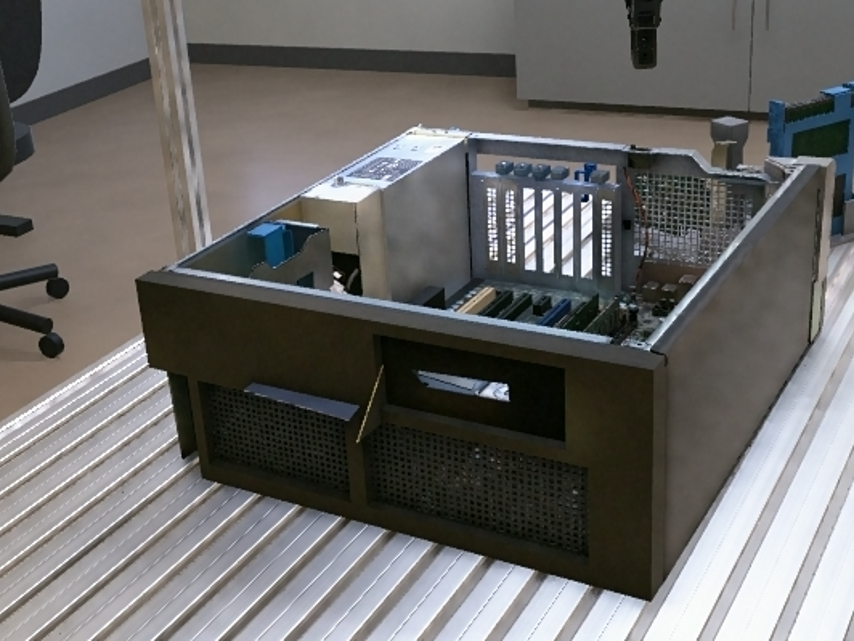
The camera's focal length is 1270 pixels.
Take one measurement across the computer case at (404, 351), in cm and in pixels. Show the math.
Real span: about 52.5 cm
Endpoints: (143, 330), (787, 383)
Span in pixels = sqrt((787 - 143)^2 + (383 - 330)^2) = 646 px
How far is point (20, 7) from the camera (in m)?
2.782
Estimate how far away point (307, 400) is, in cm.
93.2
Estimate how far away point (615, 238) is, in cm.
123.7
